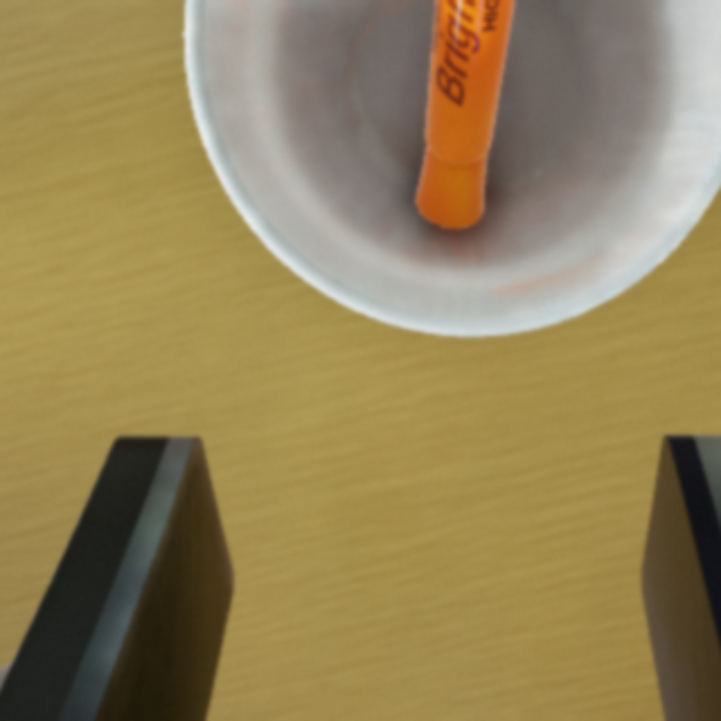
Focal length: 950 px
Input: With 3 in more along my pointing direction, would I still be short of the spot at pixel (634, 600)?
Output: yes
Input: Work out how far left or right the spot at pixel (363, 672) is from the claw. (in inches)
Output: left: 1.3 in
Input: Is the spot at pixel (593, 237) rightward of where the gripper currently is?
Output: yes
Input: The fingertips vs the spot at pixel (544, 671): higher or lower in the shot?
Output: higher
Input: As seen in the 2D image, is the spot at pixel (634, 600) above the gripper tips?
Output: no
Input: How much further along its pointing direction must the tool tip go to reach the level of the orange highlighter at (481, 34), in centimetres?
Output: 14.8 cm
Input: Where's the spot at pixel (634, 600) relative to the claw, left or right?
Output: right
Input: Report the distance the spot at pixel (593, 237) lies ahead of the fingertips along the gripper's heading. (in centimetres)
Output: 14.1 cm
